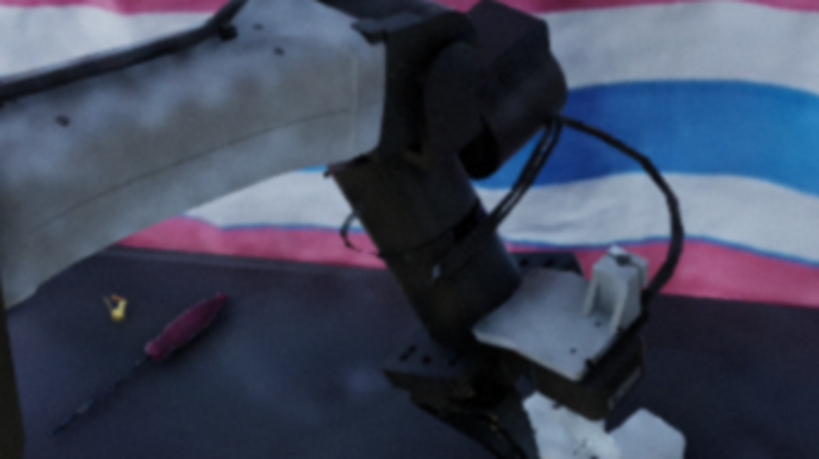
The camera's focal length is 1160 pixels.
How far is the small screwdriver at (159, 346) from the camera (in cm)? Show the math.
Actual size: about 15.4 cm
Edges: (50, 435), (225, 294)
Apparent size = sqrt((225 - 50)^2 + (435 - 294)^2) = 225 px
Depth = focal length * actual size / apparent size = 1160 * 15.4 / 225 = 79.4 cm
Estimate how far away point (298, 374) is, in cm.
80.5
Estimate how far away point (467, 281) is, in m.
0.559
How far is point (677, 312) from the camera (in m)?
0.835
